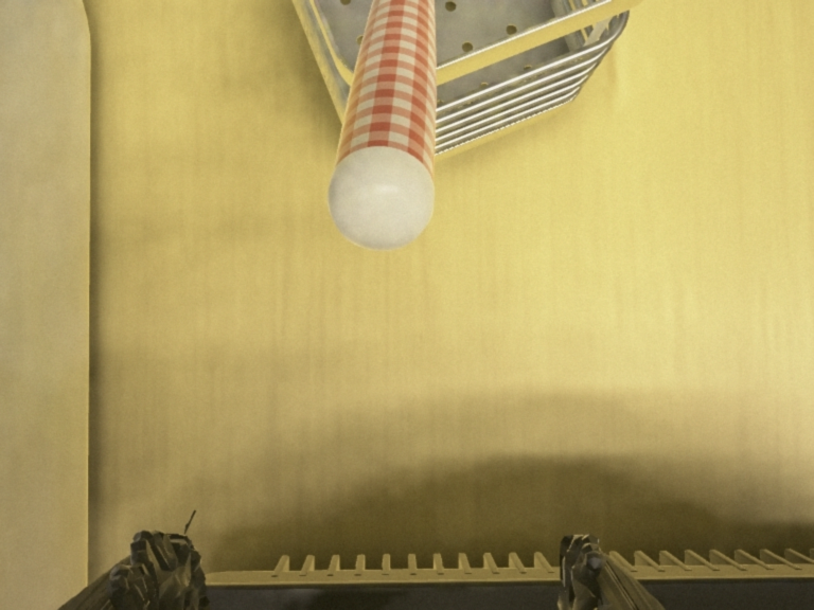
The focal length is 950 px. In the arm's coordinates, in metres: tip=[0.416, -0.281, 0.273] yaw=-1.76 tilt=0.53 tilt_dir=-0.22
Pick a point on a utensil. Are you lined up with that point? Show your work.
Utensil: pixel (395, 48)
Where the gripper would land: (388, 434)
Error right in the image ≈ 0.000 m
Error up in the image ≈ 0.074 m
Image right, in the arm's axes = (cos(yaw), sin(yaw)) = (cos(-1.76), sin(-1.76)) = (-0.188, -0.982)
Image up, in the arm's axes = (-sin(yaw), cos(yaw)) = (0.982, -0.188)
Move = error right × image right + error up × image up = 0.000 × (-0.188, -0.982) + 0.074 × (0.982, -0.188) = (0.073, -0.014) m
Target = tip + move = (0.416, -0.281) + (0.073, -0.014) = (0.489, -0.295) m
Length of the move = √(0.073² + (-0.014)²) = 0.074 m
Lined up (within 0.02 m)? 0.074 ≥ 0.02, so no
